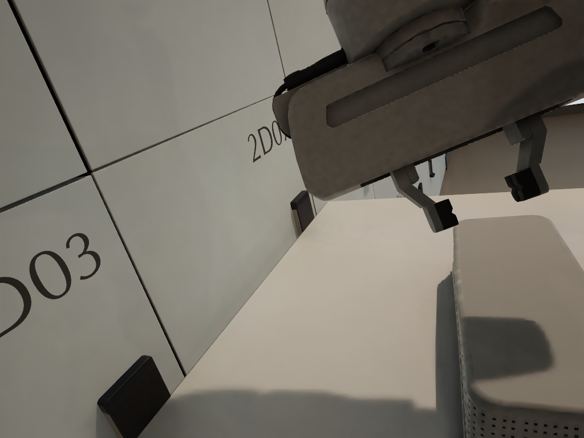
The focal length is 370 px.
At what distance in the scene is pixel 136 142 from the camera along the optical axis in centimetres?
34.1

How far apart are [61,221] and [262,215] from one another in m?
0.28

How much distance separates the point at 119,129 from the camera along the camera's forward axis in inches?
12.81

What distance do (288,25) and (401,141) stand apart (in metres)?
0.47

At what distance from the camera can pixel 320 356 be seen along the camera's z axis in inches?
14.01

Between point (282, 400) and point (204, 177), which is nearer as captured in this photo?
point (282, 400)

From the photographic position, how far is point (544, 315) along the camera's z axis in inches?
10.10

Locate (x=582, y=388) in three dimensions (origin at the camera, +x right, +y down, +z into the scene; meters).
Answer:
(0.158, 0.092, 0.204)

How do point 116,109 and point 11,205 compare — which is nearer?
point 11,205

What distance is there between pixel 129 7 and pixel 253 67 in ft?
0.66

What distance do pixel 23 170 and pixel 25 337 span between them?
114 mm

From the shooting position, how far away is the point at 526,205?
523 millimetres

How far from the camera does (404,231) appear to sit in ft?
1.76

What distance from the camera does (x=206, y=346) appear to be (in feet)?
1.37

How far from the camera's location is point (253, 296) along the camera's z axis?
0.48 metres

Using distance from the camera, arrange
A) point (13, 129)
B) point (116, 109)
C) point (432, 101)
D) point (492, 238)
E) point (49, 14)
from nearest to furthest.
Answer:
point (432, 101) < point (13, 129) < point (49, 14) < point (116, 109) < point (492, 238)

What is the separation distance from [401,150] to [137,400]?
0.972ft

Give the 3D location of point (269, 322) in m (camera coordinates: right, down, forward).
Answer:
(-0.025, 0.116, 0.421)

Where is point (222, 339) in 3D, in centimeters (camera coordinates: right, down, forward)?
(-7.7, 13.3, 41.4)

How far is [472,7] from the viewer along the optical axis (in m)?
0.22

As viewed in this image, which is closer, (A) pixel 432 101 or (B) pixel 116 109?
(A) pixel 432 101

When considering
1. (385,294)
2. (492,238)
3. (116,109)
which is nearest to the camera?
(116,109)

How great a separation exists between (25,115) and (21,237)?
0.08 m
